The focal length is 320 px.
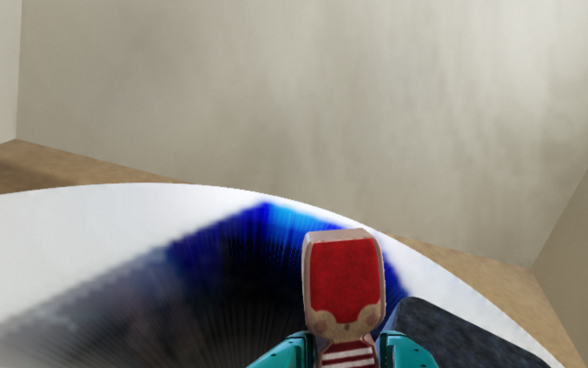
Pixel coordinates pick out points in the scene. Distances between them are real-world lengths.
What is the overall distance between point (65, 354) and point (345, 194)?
187.3 cm

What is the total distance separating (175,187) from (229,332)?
0.861 feet

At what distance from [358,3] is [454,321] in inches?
70.05

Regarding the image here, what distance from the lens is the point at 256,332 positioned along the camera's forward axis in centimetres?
31.1

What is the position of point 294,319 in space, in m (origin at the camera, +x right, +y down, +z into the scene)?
(0.005, 0.129, 0.332)

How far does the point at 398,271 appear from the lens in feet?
1.457

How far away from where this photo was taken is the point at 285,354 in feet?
0.339

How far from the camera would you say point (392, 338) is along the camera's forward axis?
0.356ft

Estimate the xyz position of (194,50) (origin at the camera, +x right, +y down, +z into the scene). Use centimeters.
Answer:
(-51.5, -72.8, 181.1)

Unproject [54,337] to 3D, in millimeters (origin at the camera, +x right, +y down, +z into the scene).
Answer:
(-164, 106, 276)

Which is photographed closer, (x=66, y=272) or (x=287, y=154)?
(x=66, y=272)

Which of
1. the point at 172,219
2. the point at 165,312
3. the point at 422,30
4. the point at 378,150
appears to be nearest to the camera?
the point at 165,312

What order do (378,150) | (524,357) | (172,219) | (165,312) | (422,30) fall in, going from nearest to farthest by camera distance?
1. (524,357)
2. (165,312)
3. (172,219)
4. (422,30)
5. (378,150)

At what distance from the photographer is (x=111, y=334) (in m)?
0.285

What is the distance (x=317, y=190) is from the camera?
6.811ft

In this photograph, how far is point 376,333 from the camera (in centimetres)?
33.7

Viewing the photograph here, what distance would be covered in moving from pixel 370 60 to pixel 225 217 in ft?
5.129

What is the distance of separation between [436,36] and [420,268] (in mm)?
1641

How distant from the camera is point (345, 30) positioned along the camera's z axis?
66.47 inches

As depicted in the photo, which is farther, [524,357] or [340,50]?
[340,50]

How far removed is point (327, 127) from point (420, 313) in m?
1.740

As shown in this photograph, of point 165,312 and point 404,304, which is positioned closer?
point 404,304

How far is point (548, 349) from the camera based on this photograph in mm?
1471
